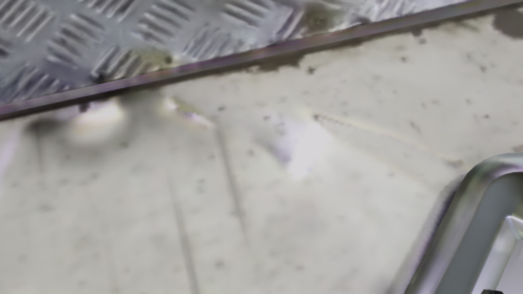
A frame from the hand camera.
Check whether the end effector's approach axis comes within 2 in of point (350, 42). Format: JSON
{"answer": false}
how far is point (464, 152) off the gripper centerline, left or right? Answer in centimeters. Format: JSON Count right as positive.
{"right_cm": 13.2}
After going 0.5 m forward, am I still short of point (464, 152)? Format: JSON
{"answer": false}
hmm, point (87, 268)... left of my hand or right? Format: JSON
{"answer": "left"}
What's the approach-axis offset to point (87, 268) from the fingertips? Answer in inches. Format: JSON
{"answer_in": 7.1}
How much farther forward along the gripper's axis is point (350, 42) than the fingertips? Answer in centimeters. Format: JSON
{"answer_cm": 30.9}
